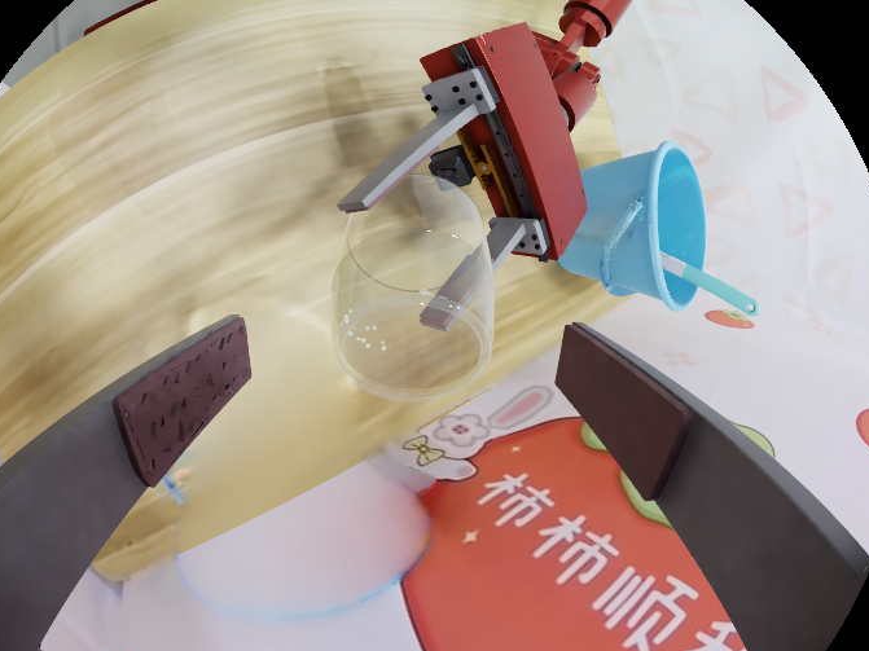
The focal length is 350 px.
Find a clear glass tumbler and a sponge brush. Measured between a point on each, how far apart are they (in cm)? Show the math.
Clear glass tumbler: at (420, 245), depth ~ 11.0 cm
Sponge brush: at (677, 264), depth ~ 33.4 cm
Offset in the image plane ~ 35.4 cm
Depth offset = 33.4 - 11.0 = 22.4 cm
Total distance = sqrt(offset in the image plane**2 + depth offset**2) = sqrt(35.4**2 + 22.4**2) = 41.9 cm
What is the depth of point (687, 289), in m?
0.341
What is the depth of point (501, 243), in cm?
20.0
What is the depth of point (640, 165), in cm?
25.8
